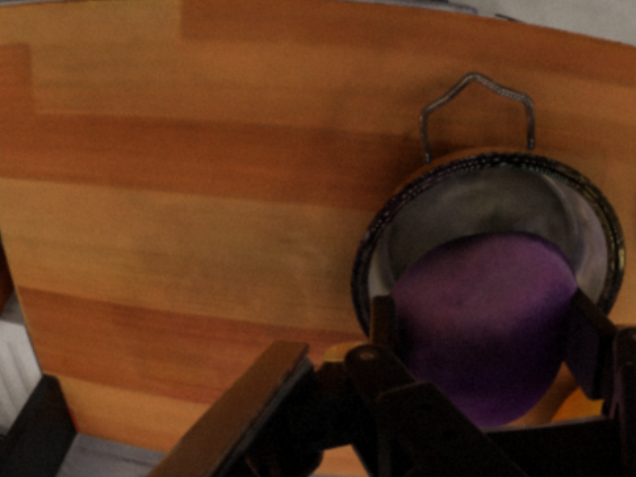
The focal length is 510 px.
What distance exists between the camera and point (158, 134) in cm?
19.1

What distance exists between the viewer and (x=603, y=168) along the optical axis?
176mm

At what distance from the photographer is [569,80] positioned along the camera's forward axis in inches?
6.38

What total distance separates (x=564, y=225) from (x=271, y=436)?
0.147 metres

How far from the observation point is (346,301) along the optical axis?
217 millimetres

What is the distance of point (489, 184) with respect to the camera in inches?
7.21

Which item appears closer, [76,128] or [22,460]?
[76,128]

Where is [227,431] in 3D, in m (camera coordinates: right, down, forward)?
(-0.016, 0.034, 0.086)

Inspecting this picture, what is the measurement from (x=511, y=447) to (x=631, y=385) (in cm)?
2.7

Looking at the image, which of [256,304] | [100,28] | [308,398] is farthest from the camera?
[256,304]

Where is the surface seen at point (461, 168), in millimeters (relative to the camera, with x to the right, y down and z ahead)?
(44, -22, 153)

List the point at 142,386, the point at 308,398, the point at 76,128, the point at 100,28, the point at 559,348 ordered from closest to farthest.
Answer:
the point at 308,398
the point at 559,348
the point at 100,28
the point at 76,128
the point at 142,386

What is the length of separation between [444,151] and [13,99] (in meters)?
0.180

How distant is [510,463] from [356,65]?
0.139 m

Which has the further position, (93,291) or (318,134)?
(93,291)

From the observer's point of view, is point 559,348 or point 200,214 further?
point 200,214

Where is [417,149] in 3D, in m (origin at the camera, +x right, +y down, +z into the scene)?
(0.036, -0.032, 0.182)

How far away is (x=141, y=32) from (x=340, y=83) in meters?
0.077

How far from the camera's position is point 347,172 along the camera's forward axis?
0.622 ft

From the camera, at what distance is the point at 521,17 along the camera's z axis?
0.652m

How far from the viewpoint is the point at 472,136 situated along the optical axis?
17.7 centimetres

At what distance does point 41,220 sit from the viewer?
8.53 inches

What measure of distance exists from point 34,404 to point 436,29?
271mm
